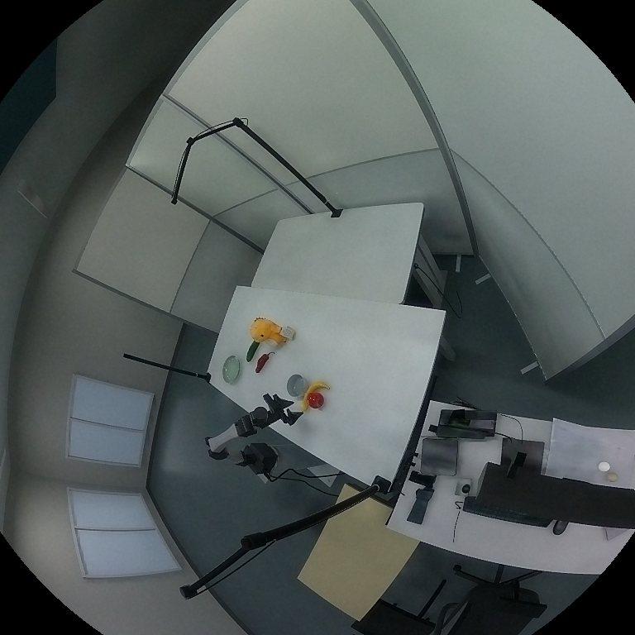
Of the two, the monitor at pixel (520,472) and the orange toy dinosaur at pixel (266,326), the farther is the orange toy dinosaur.
The orange toy dinosaur at pixel (266,326) and the monitor at pixel (520,472) sit about 1.29 m from each other.
The distance between the lens and the point at (193,299) is 2.27 m.
The camera sees the point at (486,250) at a depth of 1.31 m.
The point at (284,196) appears at a camera distance of 1.67 m.
The point at (274,159) is at a depth of 1.32 m.
The point at (339,323) lies at roughly 1.32 m from the camera.
From the lens, the point at (320,389) is about 1.26 m away.
